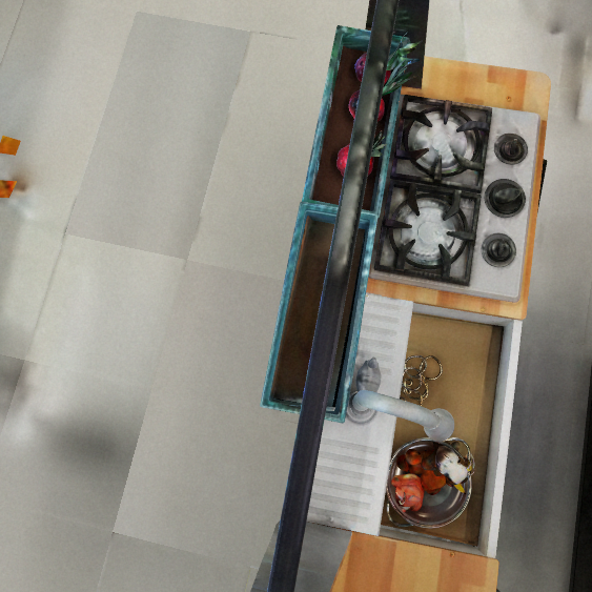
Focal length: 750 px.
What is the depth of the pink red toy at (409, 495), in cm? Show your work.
Real size ~ 5.1 cm
Endpoints: (404, 474), (413, 510)
Size in pixels = sqrt((413 - 404)**2 + (510 - 474)**2) = 37 px
Distance from the camera = focal length * real size / size in pixels = 750 * 5.1 / 37 = 103.4 cm
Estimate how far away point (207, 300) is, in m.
1.70
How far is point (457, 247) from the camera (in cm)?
109.7
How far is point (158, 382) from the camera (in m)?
1.65
